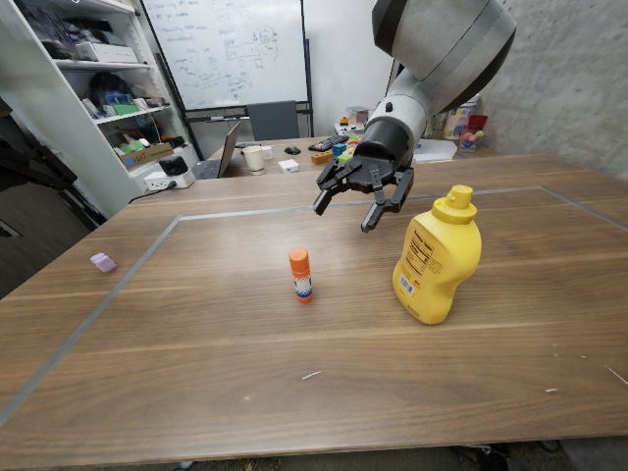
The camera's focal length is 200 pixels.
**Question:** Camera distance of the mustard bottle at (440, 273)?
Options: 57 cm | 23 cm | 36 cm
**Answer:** 23 cm

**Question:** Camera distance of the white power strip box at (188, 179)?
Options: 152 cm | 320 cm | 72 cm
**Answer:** 72 cm

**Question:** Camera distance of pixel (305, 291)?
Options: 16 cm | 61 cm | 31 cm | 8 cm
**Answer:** 31 cm

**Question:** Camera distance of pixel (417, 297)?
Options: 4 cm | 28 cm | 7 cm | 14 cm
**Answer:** 28 cm

